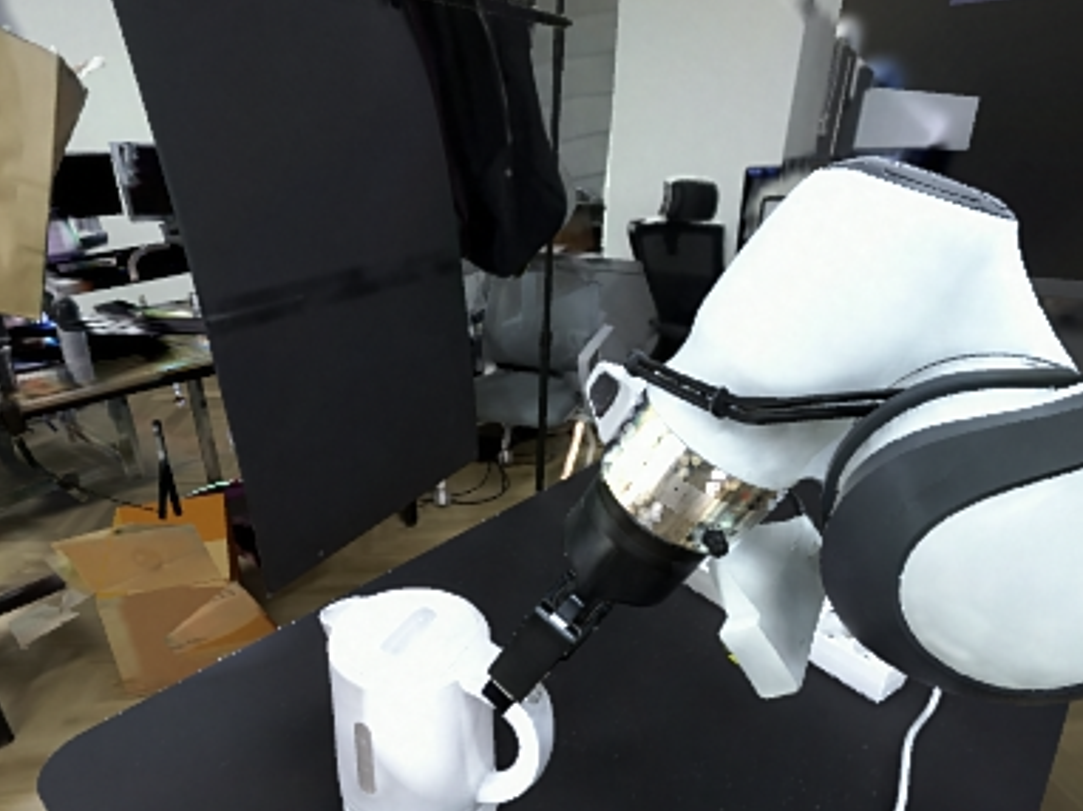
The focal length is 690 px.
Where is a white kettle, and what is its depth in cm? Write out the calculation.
Pixel: (403, 693)
Edge pixels: (334, 723), (549, 698)
Span in pixels = sqrt((549 - 334)**2 + (723 - 698)**2) = 216 px
Actual span ~ 16.2 cm
Depth = focal length * actual span / span in pixels = 690 * 16.2 / 216 = 51.8 cm
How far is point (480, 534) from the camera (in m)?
1.010
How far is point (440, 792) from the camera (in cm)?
52.1
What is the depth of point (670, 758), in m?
0.634
